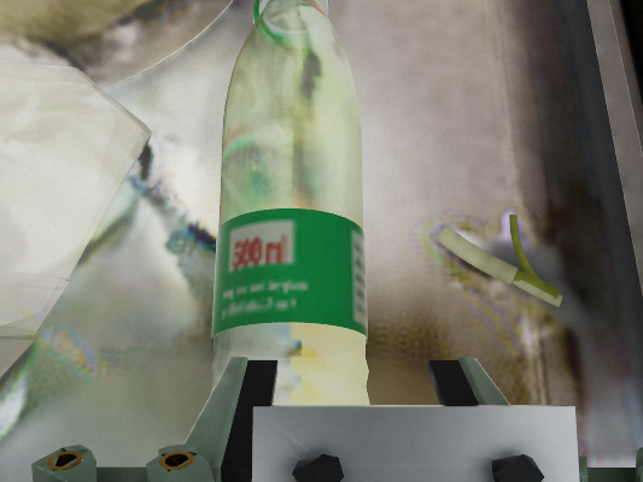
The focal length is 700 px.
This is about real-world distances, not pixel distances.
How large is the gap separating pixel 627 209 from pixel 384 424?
0.274 metres

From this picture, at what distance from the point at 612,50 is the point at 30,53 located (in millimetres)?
266

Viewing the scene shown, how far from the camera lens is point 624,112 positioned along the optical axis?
12.03 inches

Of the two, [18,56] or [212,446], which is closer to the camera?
[212,446]

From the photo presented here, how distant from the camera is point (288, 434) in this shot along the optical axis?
0.191 feet

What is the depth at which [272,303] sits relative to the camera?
25.0cm

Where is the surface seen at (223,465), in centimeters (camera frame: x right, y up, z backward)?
(-1.8, -4.2, -13.1)

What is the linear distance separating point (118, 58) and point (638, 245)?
25.5 centimetres

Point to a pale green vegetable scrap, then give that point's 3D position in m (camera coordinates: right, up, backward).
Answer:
(487, 264), at (0.076, -0.011, -0.321)

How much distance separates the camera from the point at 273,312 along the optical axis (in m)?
0.248

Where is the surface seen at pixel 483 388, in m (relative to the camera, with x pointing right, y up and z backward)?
(0.037, -0.034, -0.160)

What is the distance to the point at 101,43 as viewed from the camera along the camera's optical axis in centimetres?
33.2

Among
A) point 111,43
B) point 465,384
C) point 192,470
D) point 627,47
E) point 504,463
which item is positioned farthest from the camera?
point 111,43

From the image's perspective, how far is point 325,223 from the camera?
10.40 inches

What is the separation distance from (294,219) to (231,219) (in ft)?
0.090

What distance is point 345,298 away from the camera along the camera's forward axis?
0.850ft

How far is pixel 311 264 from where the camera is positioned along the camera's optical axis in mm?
256

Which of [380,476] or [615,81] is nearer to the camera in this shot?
[380,476]
